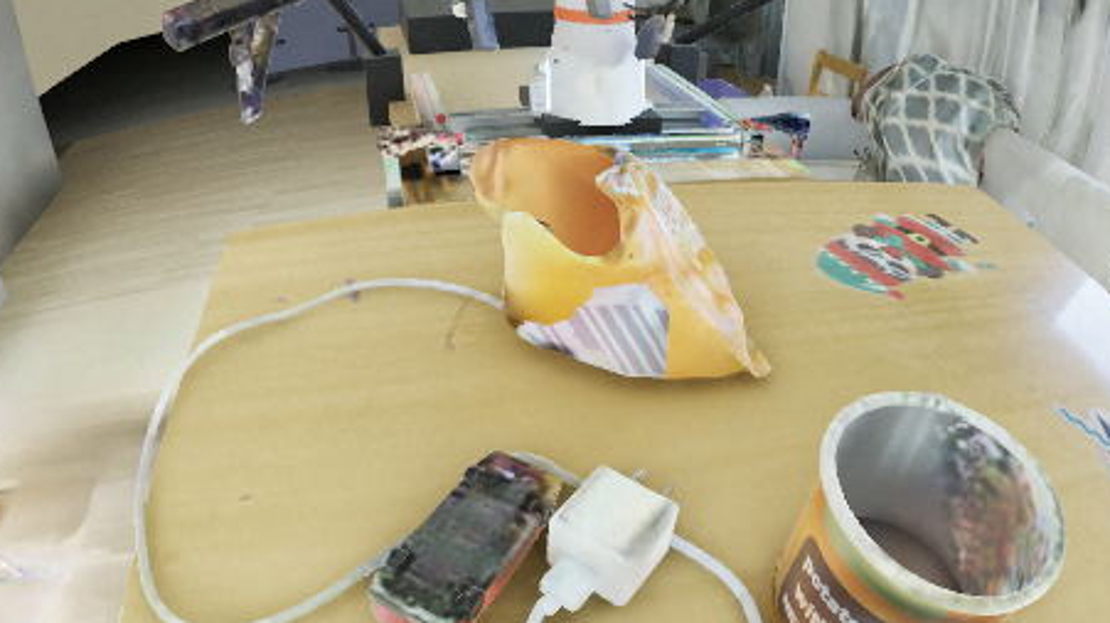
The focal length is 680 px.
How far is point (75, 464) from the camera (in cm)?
166.2
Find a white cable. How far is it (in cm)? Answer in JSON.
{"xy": [572, 589], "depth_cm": 19.7}
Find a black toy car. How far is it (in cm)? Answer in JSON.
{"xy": [446, 594], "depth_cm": 19.0}
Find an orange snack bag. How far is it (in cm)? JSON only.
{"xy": [577, 289], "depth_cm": 26.9}
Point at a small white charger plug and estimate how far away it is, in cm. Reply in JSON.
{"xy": [601, 540], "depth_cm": 20.0}
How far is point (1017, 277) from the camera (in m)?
0.353
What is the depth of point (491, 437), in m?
0.272
